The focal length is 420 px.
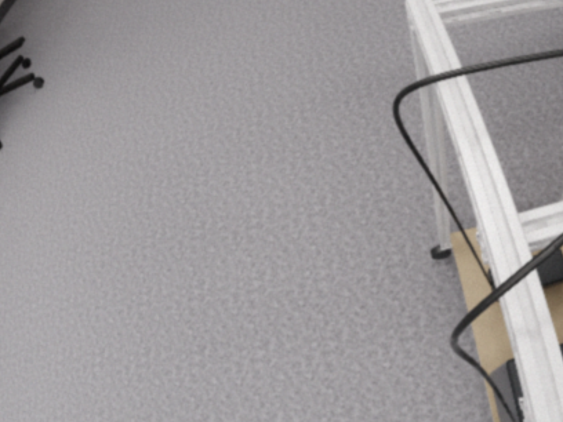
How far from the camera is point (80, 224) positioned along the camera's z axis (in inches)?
50.17

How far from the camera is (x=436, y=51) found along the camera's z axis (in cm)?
26.8

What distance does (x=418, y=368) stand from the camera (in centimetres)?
75.4

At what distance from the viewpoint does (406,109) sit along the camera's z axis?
40.12 inches

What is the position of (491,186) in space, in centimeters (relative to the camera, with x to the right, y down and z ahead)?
(11.5, -1.1, 21.2)

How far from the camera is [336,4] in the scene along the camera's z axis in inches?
51.64

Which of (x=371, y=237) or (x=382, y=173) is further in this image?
(x=382, y=173)

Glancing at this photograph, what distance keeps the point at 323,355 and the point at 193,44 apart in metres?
1.188

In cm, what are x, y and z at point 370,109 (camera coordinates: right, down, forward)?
(22.9, -26.4, 106.0)

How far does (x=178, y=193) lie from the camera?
3.841ft

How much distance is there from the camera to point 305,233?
973 millimetres

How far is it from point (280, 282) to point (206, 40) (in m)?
0.979

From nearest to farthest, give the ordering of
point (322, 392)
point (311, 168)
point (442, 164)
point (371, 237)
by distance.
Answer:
point (442, 164) < point (322, 392) < point (371, 237) < point (311, 168)

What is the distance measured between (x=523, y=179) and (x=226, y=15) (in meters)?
1.228

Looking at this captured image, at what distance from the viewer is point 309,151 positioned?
3.514ft

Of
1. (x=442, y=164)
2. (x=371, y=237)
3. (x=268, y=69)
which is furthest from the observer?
(x=268, y=69)

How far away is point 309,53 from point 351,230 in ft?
2.022

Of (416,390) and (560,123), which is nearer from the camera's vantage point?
(416,390)

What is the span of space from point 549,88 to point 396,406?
844 mm

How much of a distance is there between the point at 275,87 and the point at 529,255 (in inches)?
44.00

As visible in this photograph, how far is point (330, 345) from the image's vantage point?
0.841m

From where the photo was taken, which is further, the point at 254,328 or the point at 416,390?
the point at 254,328

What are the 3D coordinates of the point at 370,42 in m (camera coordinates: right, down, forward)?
(0.257, -0.505, 1.172)
